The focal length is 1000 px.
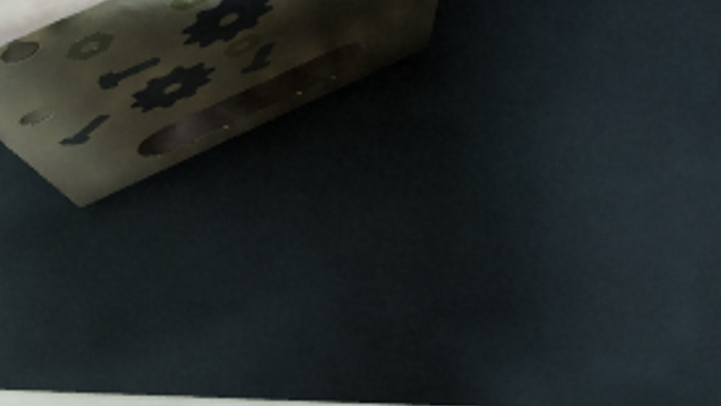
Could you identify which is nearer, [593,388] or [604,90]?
[593,388]

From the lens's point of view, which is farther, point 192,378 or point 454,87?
point 454,87

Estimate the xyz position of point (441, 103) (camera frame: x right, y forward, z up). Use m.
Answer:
(0.027, 0.334, 0.033)

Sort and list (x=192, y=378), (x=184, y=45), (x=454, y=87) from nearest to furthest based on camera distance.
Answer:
1. (x=184, y=45)
2. (x=192, y=378)
3. (x=454, y=87)

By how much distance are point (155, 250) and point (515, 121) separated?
12.5 cm

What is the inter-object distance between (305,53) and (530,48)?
3.52 inches

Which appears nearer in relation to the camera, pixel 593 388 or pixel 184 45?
pixel 184 45

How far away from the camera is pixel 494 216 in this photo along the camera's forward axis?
1.071 feet

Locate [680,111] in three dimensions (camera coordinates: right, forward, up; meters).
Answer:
(0.105, 0.335, 0.030)

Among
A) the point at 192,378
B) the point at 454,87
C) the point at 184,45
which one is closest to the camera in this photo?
the point at 184,45

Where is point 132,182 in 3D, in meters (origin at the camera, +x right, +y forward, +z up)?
(-0.074, 0.324, 0.007)

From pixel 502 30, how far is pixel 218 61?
0.383ft

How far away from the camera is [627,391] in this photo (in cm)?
31.6

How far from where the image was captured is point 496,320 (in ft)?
1.048

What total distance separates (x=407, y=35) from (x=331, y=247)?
0.072m

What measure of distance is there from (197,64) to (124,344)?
0.339 ft

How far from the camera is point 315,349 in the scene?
1.037 feet

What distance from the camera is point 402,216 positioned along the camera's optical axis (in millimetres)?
326

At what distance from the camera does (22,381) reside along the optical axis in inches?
12.29

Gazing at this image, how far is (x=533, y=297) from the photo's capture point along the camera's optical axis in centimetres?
32.1

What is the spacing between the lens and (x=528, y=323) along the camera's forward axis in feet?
1.048

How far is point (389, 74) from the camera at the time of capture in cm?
33.6

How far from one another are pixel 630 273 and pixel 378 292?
7.9cm
